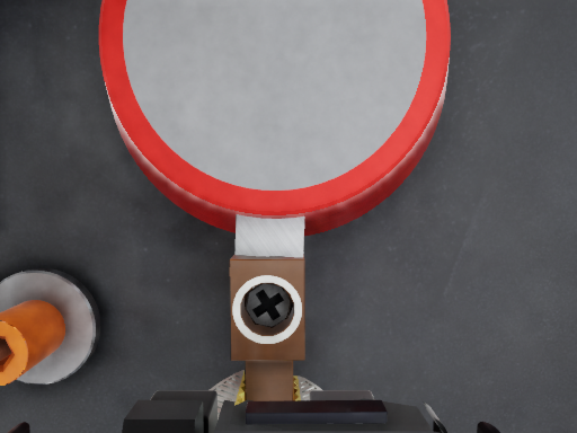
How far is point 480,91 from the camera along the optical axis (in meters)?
0.218

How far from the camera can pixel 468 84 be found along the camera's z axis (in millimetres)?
217

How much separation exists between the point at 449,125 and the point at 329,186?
0.329ft

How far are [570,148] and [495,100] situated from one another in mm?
44

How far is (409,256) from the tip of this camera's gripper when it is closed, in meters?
0.094

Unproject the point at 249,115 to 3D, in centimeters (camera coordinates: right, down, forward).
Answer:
(-1.3, -3.4, 14.9)

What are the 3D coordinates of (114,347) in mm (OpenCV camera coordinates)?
(-87, 66, 224)

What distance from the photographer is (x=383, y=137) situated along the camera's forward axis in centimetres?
14.9

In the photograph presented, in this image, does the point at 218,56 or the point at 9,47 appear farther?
the point at 9,47

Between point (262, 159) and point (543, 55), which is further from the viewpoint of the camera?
point (543, 55)

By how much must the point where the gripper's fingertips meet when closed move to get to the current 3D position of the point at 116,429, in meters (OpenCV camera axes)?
(-0.080, 0.037, 0.045)

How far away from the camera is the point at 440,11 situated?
147 millimetres

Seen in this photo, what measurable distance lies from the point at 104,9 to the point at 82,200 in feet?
0.335

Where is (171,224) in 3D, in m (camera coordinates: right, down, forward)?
(-0.057, 0.004, 0.220)

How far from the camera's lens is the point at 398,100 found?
149 mm

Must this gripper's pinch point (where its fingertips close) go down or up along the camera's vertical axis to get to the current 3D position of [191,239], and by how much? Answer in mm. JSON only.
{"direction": "up", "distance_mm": 60}

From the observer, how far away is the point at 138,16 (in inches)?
5.78

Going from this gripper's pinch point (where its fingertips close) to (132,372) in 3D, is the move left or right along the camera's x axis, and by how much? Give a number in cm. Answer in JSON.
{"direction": "left", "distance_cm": 7.2}

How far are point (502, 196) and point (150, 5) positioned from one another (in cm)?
17.9

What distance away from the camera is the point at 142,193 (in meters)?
0.219

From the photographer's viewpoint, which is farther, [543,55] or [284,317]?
[543,55]

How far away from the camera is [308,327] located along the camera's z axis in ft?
0.737

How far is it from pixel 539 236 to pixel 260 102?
6.32 inches

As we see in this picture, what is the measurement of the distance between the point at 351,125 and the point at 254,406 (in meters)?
0.095

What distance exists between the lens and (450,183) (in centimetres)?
22.1
